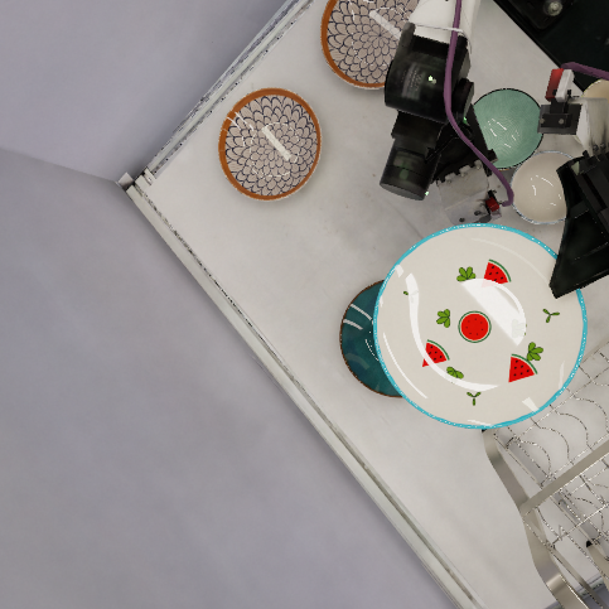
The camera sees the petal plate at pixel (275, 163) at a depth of 998 mm.
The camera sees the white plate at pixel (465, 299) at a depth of 541 mm.
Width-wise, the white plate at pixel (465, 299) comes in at 208 mm.
